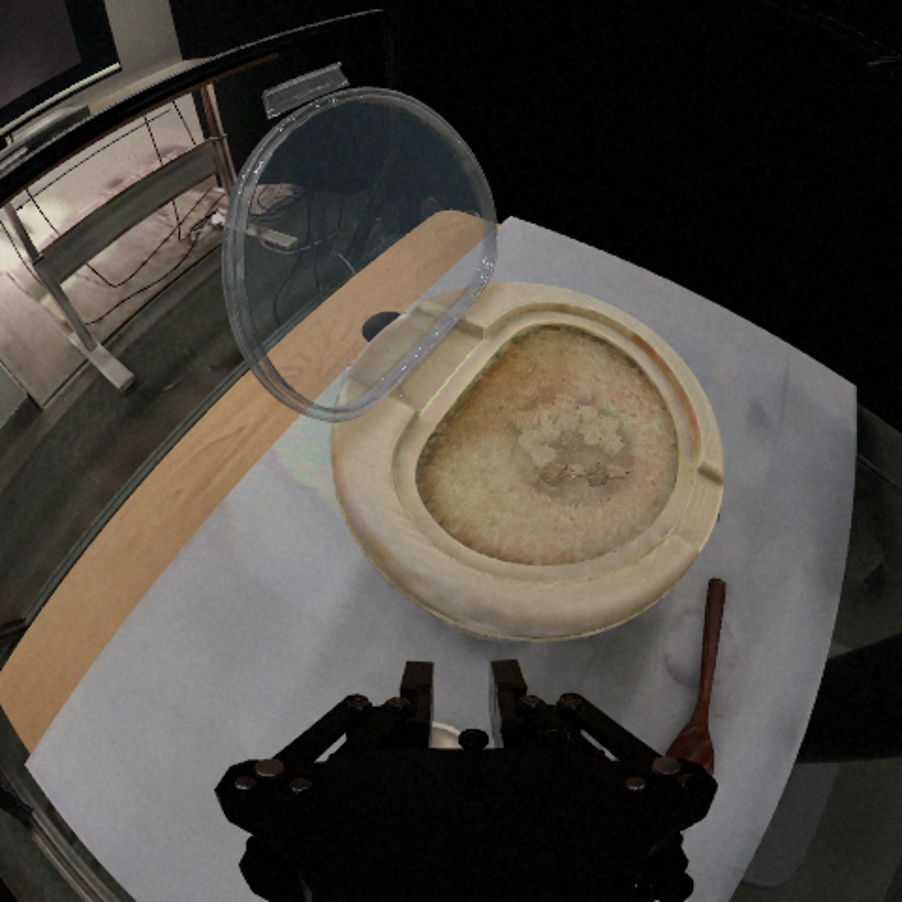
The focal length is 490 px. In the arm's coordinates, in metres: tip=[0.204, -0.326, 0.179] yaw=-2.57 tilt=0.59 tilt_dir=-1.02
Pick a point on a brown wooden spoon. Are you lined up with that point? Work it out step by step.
Brown wooden spoon: at (688, 745)
Spot straight below the gripper: (452, 702)
Gap right in the image ≈ 0.162 m
Gap up in the image ≈ -0.045 m
Image right, in the arm's axes = (cos(yaw), sin(yaw)) = (cos(-2.57), sin(-2.57)) = (-0.841, -0.541)
Image up, in the arm's axes = (-sin(yaw), cos(yaw)) = (0.541, -0.841)
Move = gap right · image right + gap up · image up = 0.162 · (-0.841, -0.541) + (-0.045) · (0.541, -0.841) = (-0.161, -0.050) m
Goal = tip + move = (0.204, -0.326) + (-0.161, -0.050) = (0.043, -0.376) m
Length of the move = √((-0.161)² + (-0.050)²) = 0.169 m
Lined up (within 0.02 m)? 0.169 ≥ 0.02, so no
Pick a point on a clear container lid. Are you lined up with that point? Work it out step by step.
Clear container lid: at (365, 258)
Spot straight below the gripper: (452, 702)
Gap right in the image ≈ -0.039 m
Gap up in the image ≈ 0.161 m
Image right, in the arm's axes = (cos(yaw), sin(yaw)) = (cos(-2.57), sin(-2.57)) = (-0.841, -0.541)
Image up, in the arm's axes = (-sin(yaw), cos(yaw)) = (0.541, -0.841)
Move = gap right · image right + gap up · image up = -0.039 · (-0.841, -0.541) + 0.161 · (0.541, -0.841) = (0.120, -0.114) m
Goal = tip + move = (0.204, -0.326) + (0.120, -0.114) = (0.324, -0.440) m
Length of the move = √(0.120² + (-0.114)²) = 0.166 m
Lined up (within 0.02 m)? 0.166 ≥ 0.02, so no
